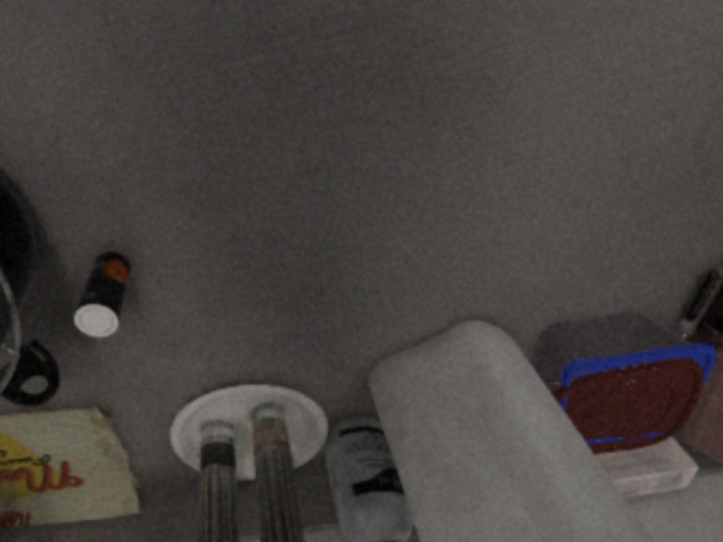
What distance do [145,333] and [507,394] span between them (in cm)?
41.2

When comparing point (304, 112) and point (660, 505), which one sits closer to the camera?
point (304, 112)

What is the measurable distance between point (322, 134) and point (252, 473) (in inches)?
21.31

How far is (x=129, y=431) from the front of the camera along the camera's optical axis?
2.040 ft

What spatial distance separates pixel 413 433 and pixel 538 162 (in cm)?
31.4

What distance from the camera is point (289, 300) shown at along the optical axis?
55.1 centimetres

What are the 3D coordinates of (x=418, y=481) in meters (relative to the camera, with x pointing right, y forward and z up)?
(0.044, 0.535, -0.225)

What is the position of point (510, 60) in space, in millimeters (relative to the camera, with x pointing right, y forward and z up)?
(112, 456, 182)

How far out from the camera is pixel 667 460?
0.731 meters

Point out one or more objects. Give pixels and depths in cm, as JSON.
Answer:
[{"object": "small black shaker", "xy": [112, 274], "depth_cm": 41.8}, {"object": "white paper towel roll", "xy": [464, 398], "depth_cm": 57.7}]

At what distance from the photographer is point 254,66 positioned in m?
0.388

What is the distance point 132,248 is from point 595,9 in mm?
464

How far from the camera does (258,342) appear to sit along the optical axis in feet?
1.899

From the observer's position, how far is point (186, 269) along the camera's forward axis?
487 millimetres

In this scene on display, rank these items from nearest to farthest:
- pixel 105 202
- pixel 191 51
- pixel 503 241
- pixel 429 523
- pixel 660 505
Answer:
pixel 191 51, pixel 105 202, pixel 429 523, pixel 503 241, pixel 660 505

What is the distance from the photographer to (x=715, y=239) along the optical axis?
25.92 inches

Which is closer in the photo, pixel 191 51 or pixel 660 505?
pixel 191 51

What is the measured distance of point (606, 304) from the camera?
2.252 feet
